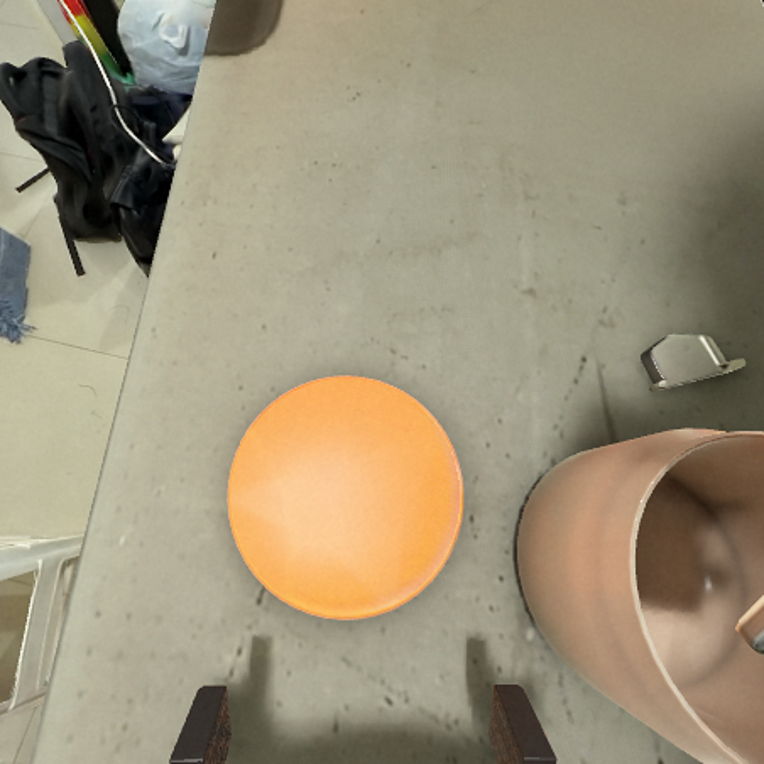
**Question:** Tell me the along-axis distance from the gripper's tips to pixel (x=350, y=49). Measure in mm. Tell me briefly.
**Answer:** About 201 mm.

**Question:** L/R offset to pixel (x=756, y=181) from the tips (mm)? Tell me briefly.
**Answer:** 217 mm right, roughly.

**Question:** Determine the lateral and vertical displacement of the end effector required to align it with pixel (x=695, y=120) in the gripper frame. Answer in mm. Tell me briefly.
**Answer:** Move the gripper 196 mm right and 203 mm up.

